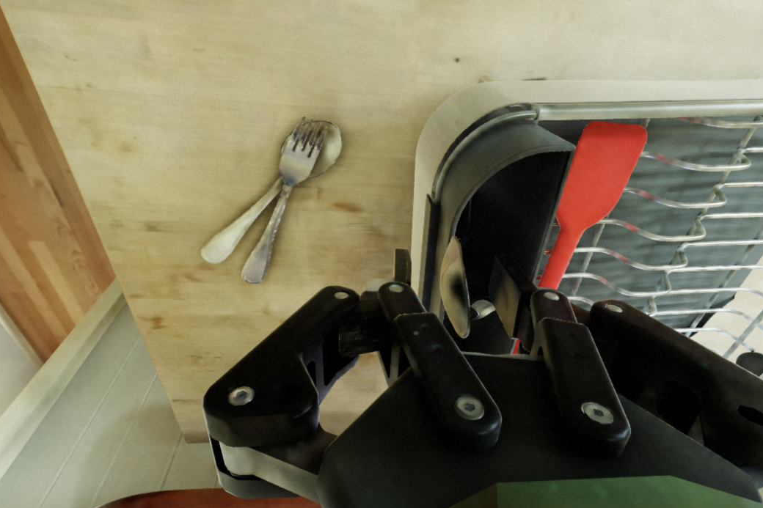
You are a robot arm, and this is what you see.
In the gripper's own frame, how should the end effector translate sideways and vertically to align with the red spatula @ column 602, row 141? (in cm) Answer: You'd move 12.6 centimeters to the right and 4.3 centimeters up.
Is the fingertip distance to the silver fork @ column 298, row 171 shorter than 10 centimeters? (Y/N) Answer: N.
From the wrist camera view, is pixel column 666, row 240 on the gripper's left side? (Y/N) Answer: N.
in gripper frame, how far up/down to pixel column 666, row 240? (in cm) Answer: The gripper's vertical error to pixel column 666, row 240, expressed in its own frame, is 3.2 centimeters down.
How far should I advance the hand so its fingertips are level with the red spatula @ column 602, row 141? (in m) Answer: Approx. 0.126 meters.
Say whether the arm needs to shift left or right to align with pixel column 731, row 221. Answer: For pixel column 731, row 221, it's right.
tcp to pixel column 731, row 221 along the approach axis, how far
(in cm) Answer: Around 20.1 centimeters to go.
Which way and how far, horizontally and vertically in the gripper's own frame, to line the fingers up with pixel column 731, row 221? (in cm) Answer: Aligning the claw with pixel column 731, row 221 in the end effector's frame takes 31.6 centimeters to the right and 4.2 centimeters down.
